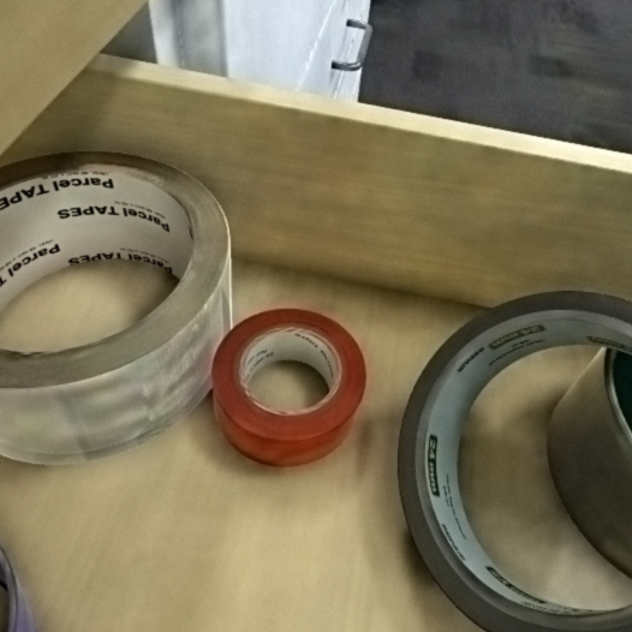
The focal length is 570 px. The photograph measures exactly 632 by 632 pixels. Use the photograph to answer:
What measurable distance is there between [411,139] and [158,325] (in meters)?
0.102

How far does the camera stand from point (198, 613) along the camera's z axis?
17.4 cm

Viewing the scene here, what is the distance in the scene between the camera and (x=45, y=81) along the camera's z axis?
0.372ft

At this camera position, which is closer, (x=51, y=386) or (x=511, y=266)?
(x=51, y=386)

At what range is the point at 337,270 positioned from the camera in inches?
9.79

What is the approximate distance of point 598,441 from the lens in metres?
0.172

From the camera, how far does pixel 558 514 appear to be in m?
0.195

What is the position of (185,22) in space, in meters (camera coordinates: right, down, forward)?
(-0.051, -0.117, 0.220)

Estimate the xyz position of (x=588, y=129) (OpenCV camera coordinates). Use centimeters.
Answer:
(82.8, -57.4, 163.1)

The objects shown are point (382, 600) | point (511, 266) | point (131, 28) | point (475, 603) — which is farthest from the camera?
point (511, 266)

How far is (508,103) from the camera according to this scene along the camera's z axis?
5.530 feet

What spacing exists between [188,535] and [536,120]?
174.8 centimetres

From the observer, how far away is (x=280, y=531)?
188mm

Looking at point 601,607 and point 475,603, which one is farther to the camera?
point 601,607

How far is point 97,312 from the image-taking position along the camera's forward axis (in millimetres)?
233

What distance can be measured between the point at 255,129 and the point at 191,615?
0.153 m

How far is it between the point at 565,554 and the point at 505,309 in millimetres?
83
